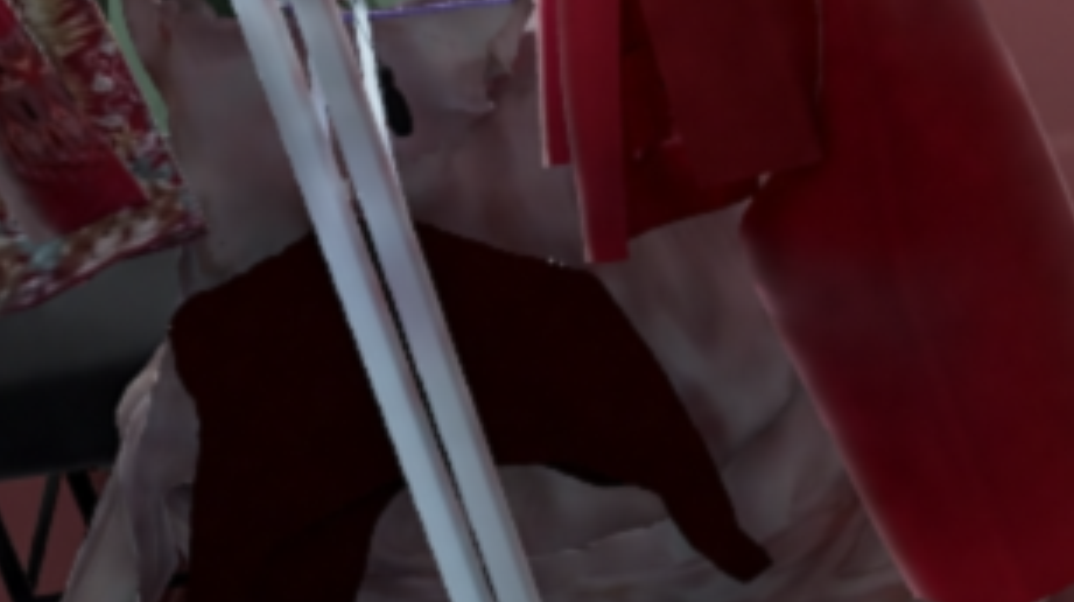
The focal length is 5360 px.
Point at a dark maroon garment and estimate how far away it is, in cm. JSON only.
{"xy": [288, 530], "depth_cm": 441.0}
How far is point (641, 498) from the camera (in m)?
4.499
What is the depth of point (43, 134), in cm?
387.4
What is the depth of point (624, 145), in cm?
386.9
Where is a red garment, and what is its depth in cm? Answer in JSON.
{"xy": [970, 477], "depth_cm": 404.5}
